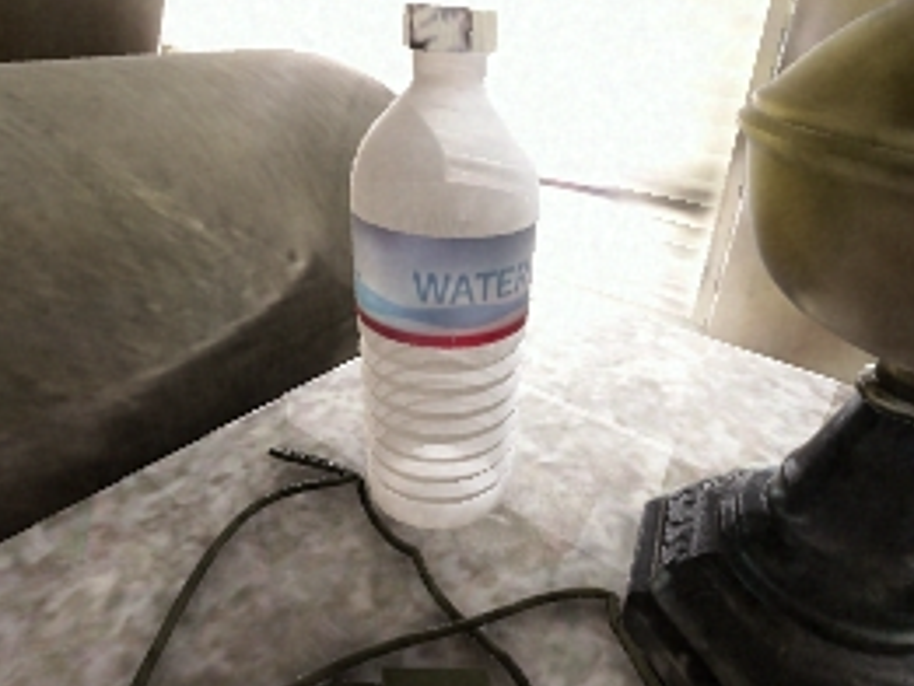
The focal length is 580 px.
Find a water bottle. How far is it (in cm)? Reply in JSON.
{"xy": [464, 320], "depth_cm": 19.2}
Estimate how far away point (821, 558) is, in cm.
18.0
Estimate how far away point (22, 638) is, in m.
0.193
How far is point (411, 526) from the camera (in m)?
0.247
